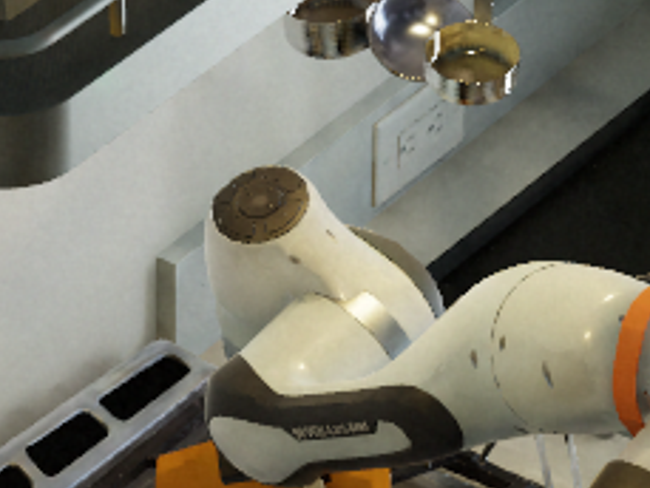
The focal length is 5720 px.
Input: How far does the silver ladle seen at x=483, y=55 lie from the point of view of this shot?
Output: That's 4.02 m.
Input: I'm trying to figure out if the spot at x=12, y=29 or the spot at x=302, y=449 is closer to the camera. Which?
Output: The spot at x=12, y=29 is in front.
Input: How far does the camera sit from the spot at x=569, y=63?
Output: Somewhere near 4.76 m.
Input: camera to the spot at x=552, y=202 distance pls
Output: I'd say 4.55 m.
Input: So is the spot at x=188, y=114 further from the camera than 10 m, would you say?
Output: no
